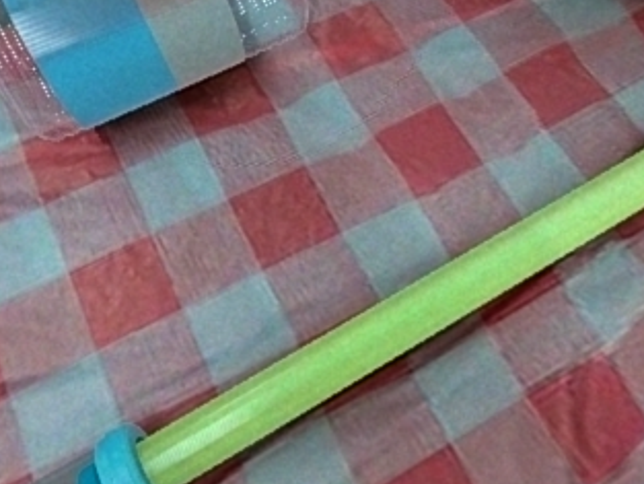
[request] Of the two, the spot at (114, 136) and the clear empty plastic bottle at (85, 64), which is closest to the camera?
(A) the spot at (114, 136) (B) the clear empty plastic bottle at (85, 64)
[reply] B
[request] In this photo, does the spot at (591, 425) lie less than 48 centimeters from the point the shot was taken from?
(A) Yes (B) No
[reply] A
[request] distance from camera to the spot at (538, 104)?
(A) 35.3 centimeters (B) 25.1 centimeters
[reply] B
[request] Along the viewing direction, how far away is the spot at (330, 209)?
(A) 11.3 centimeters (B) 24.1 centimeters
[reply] B
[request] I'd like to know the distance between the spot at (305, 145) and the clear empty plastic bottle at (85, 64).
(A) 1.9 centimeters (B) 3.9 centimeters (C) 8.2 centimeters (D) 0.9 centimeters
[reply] C
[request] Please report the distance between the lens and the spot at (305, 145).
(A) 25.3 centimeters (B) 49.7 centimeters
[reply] A
